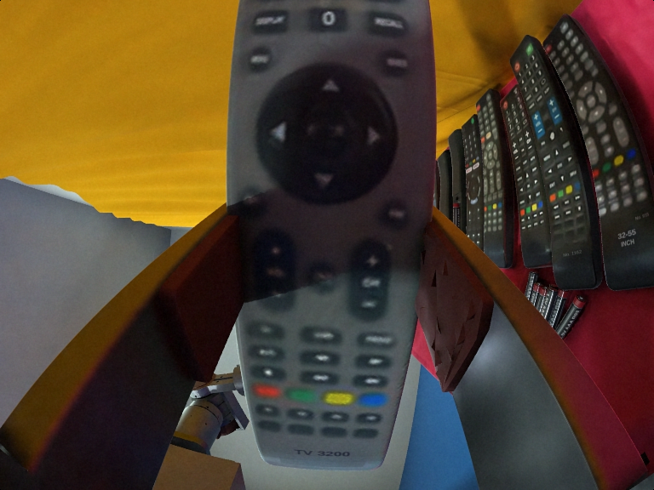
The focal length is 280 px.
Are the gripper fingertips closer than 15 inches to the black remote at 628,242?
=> Yes
